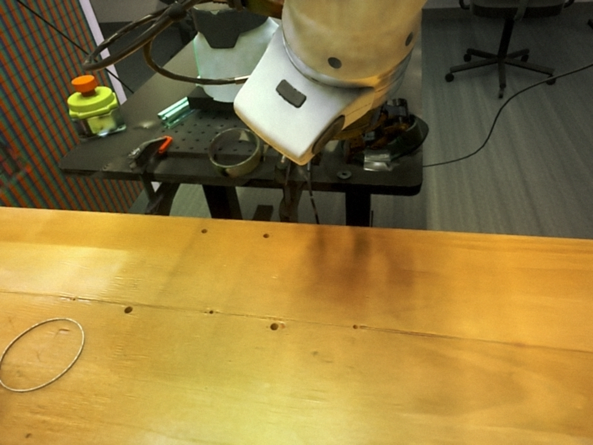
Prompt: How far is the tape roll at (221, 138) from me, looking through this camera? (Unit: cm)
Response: about 66.3 cm

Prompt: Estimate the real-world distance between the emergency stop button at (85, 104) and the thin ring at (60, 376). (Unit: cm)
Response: about 51.3 cm

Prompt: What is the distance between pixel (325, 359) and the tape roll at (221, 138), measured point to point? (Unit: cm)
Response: about 41.2 cm

